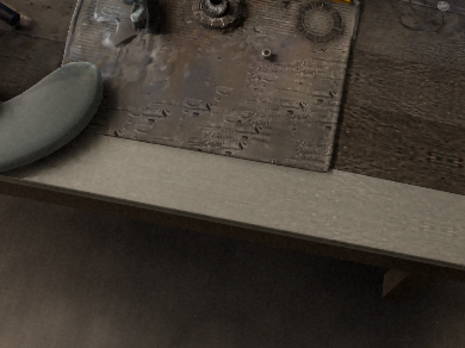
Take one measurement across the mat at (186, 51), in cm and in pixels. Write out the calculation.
Physical size ~ 54.9 cm
Endpoints: (68, 31), (345, 80)
Size in pixels = sqrt((345 - 68)**2 + (80 - 31)**2) = 281 px
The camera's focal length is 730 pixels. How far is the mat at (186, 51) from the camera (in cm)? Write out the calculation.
Depth = focal length * physical size / size in pixels = 730 * 54.9 / 281 = 142.6 cm
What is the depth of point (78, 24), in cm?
143.0
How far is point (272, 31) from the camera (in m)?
1.496
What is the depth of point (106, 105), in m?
1.376
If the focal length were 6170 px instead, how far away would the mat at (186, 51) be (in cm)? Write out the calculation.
Depth = focal length * physical size / size in pixels = 6170 * 54.9 / 281 = 1205.5 cm
